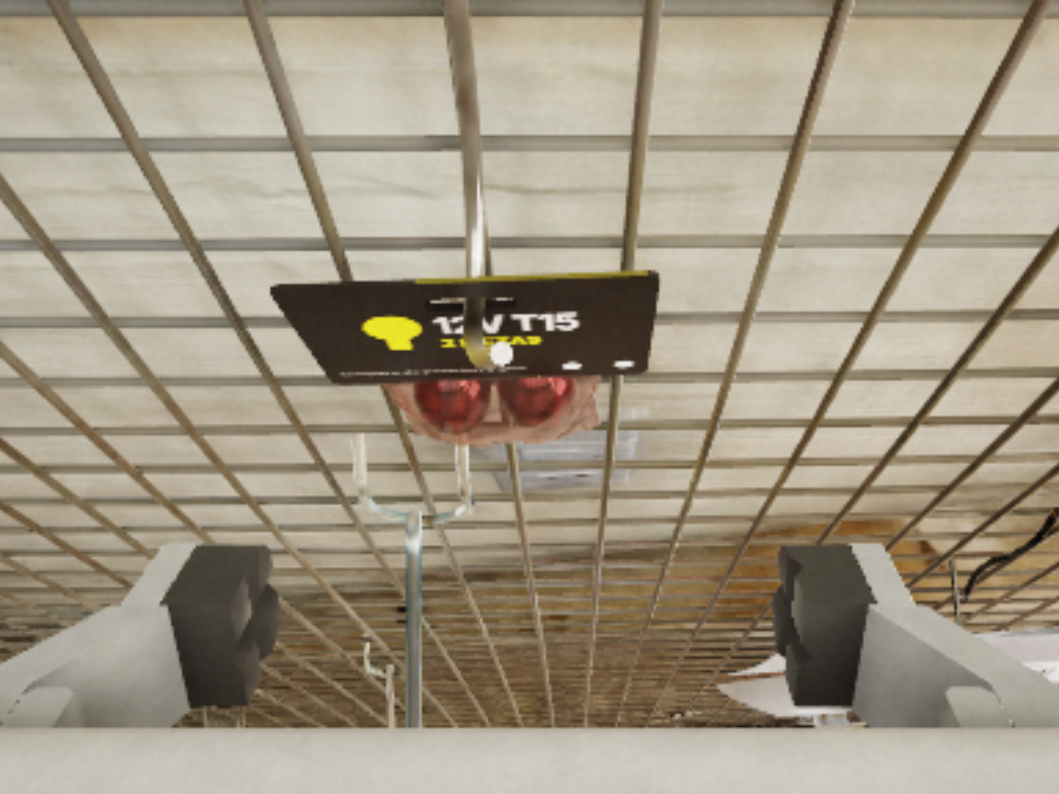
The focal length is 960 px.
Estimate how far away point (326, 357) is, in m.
0.165
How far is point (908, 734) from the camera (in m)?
0.095
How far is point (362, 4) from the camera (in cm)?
11.9
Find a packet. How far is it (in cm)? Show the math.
Position in the image: (550, 321)
Edge pixels: (320, 368), (650, 356)
Size in pixels = √((650 - 320)² + (368 - 356)²) = 330 px
True size ≈ 5.8 cm
Distance from the camera = focal length × true size / size in pixels = 960 × 5.8 / 330 = 16.9 cm
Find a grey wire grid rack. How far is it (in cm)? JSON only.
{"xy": [867, 9], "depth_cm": 12.1}
